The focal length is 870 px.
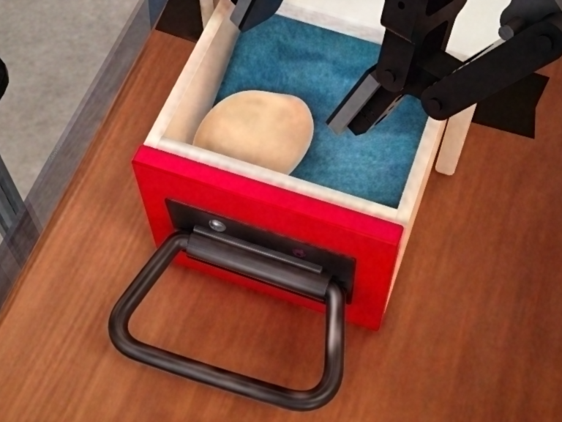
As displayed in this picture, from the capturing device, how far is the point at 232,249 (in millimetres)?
370

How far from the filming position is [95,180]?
44.4 centimetres

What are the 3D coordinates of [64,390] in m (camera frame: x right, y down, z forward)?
(-0.097, 0.080, 0.388)

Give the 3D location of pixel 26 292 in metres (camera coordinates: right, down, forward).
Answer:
(-0.121, 0.039, 0.413)

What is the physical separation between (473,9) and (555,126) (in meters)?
0.120

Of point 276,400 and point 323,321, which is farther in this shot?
point 323,321

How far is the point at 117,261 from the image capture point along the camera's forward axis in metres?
0.421

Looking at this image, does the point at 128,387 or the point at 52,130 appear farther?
the point at 52,130

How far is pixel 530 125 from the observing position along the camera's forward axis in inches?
18.17

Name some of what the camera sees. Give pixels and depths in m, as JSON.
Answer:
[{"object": "red fronted drawer", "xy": [194, 226], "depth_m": 0.372}]

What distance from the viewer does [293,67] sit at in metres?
0.406

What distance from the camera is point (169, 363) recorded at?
35.2 cm

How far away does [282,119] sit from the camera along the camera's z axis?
370mm

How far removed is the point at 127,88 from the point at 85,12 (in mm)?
967

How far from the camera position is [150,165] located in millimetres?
348

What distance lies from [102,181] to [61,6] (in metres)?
1.026

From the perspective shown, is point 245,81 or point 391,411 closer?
point 391,411

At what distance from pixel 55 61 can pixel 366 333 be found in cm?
104.3
